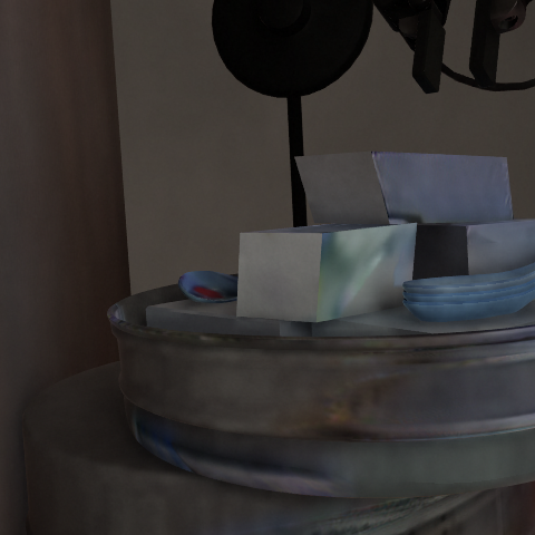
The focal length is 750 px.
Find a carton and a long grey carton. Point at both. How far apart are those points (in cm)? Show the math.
Carton: at (337, 274), depth ≈ 45.7 cm
Long grey carton: at (387, 180), depth ≈ 46.2 cm
Gap in the image plane ≈ 6.7 cm
Depth gap = 46.2 − 45.7 = 0.5 cm
Total distance = √(gap in the image plane² + depth gap²) = √(6.7² + 0.5²) = 6.7 cm
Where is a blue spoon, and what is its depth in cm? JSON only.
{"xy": [207, 284], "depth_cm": 58.5}
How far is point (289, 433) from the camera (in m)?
0.384
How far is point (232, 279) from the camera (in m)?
0.591
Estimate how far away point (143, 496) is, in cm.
44.8
